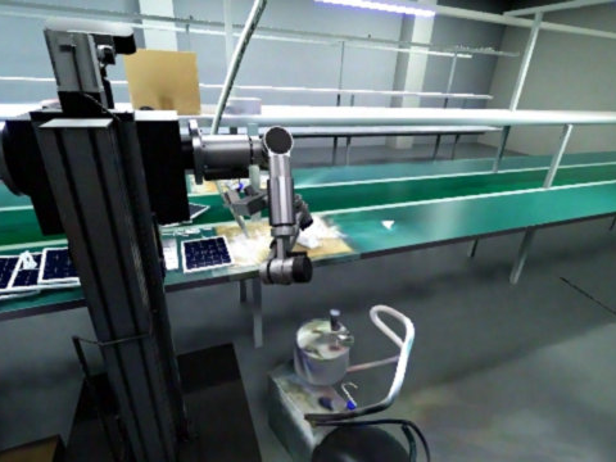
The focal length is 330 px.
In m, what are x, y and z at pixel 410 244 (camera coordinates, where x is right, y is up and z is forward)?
(0.406, -0.054, 1.303)

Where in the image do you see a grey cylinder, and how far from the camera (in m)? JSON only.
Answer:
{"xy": [320, 362], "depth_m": 1.094}

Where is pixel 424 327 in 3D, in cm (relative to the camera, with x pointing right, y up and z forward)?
(68.1, -56.6, 192.1)

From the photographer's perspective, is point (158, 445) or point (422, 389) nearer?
point (158, 445)

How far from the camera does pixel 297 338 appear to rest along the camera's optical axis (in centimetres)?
117.2

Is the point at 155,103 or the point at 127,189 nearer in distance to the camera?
the point at 127,189

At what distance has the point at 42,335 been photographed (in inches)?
69.29

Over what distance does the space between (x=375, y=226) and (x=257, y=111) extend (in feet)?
2.270

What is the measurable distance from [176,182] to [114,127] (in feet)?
0.649

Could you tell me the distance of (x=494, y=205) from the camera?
5.774ft

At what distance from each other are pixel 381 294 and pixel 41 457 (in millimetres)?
1795

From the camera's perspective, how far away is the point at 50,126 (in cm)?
46.1

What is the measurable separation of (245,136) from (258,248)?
1.623ft

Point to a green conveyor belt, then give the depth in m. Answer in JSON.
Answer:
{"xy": [366, 193], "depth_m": 1.866}

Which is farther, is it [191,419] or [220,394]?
[220,394]

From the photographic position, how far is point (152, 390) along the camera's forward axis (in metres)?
0.721

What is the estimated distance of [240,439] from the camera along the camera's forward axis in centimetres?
96.7

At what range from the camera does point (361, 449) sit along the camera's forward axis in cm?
101.8

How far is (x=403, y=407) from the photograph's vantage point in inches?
57.01

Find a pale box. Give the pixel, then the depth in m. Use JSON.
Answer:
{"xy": [241, 105], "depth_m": 1.310}
